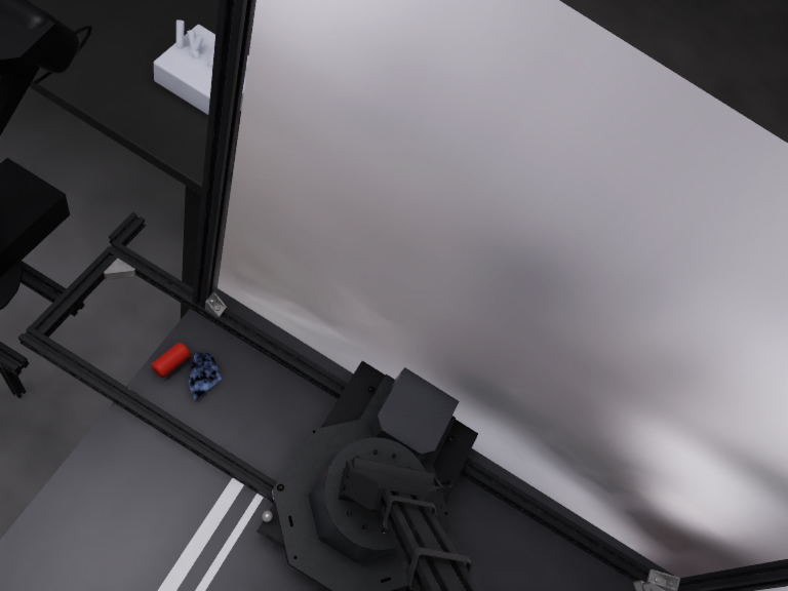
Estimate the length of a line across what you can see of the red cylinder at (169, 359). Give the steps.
Real span ≈ 5.0 cm
Endpoints: (154, 372), (186, 347)
Span in pixels = sqrt((186 - 154)^2 + (372 - 347)^2) = 41 px
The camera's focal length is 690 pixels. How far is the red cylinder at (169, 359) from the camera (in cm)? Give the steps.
Distance from the camera = focal length * real span / span in pixels = 690 * 5.0 / 41 = 84.1 cm
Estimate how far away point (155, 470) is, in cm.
83.5
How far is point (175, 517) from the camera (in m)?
0.82
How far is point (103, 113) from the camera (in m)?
1.07
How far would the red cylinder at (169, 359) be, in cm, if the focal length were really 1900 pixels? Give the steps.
Distance from the camera = focal length * real span / span in pixels = 1900 * 5.0 / 41 = 231.7 cm
